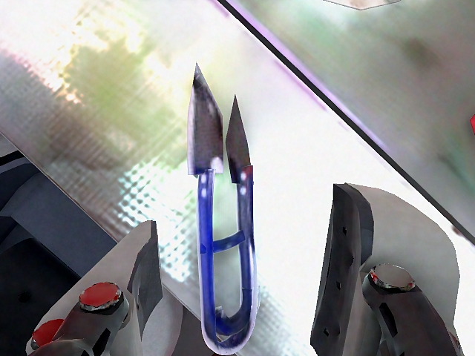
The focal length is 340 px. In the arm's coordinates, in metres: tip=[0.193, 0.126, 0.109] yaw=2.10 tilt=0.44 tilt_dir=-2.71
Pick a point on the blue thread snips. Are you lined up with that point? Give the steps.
Blue thread snips: pixel (202, 103)
Where the gripper would land: (234, 223)
Gap right in the picture: about -0.015 m
Gap up in the picture: about 0.055 m
Picture right, in the arm's axes = (cos(yaw), sin(yaw)) = (cos(2.10), sin(2.10)) = (-0.505, 0.863)
Picture up, in the arm's axes = (-sin(yaw), cos(yaw)) = (-0.863, -0.505)
Move = gap right * picture right + gap up * picture up = -0.015 * (-0.505, 0.863) + 0.055 * (-0.863, -0.505) = (-0.040, -0.041) m
Goal = tip + move = (0.193, 0.126) + (-0.040, -0.041) = (0.153, 0.085) m
Length of the move = sqrt((-0.040)^2 + (-0.041)^2) = 0.057 m
Lined up (within 0.02 m)? 0.057 >= 0.02, so no
